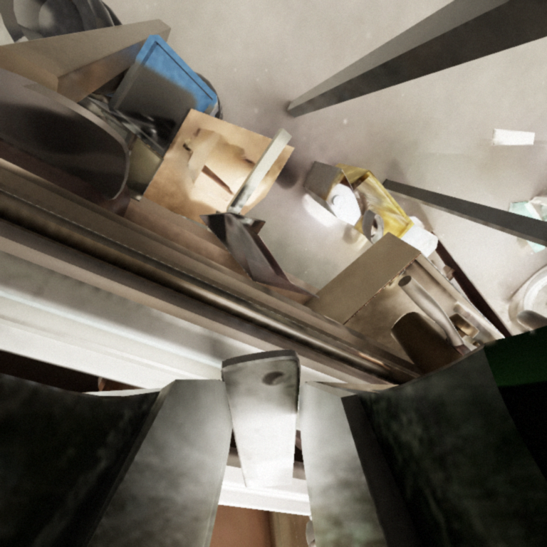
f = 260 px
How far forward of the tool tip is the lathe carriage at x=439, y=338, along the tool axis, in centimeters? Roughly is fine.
14 centimeters.
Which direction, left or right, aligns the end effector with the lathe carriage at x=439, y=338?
Easy: right.
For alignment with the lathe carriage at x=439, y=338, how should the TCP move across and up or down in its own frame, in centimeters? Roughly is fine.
You'd move 16 centimeters to the right and 8 centimeters down.
